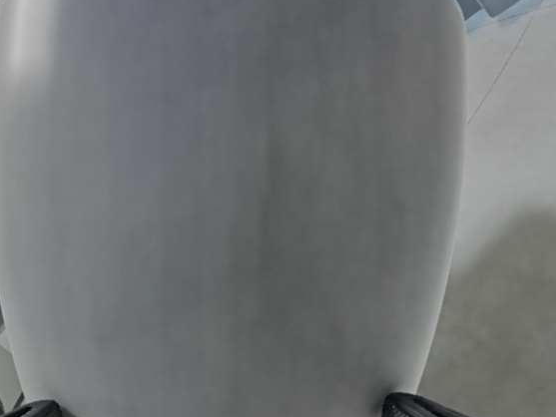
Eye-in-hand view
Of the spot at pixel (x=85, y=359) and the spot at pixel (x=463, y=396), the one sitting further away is the spot at pixel (x=463, y=396).
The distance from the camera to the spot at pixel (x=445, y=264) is 9.7cm.
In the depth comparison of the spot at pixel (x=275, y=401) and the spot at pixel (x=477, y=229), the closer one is the spot at pixel (x=275, y=401).
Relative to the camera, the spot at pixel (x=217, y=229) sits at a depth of 6.0cm.
